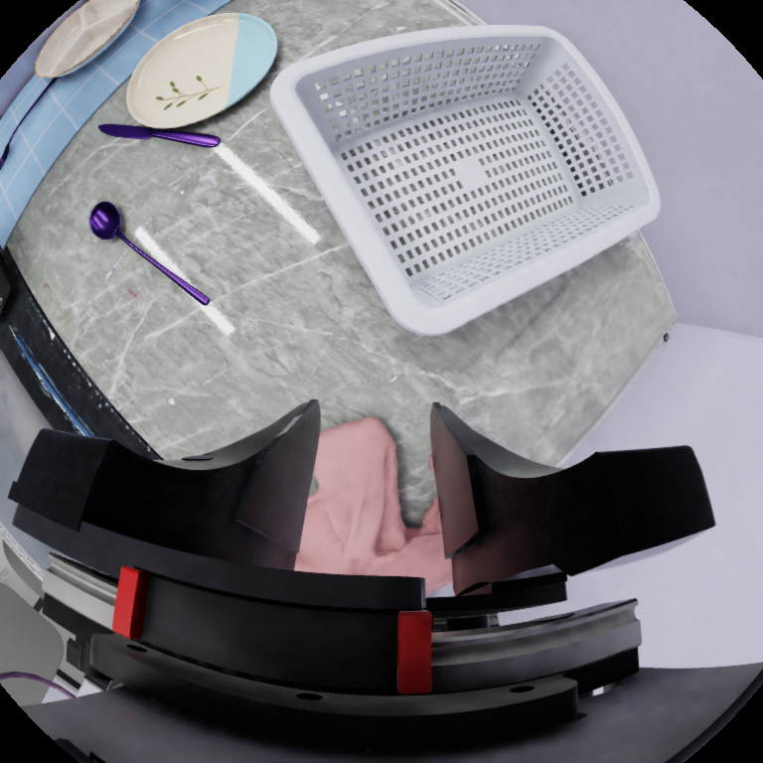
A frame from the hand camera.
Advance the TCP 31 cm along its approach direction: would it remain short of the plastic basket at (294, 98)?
No

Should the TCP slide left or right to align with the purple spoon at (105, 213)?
left

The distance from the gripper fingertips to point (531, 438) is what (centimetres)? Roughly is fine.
35

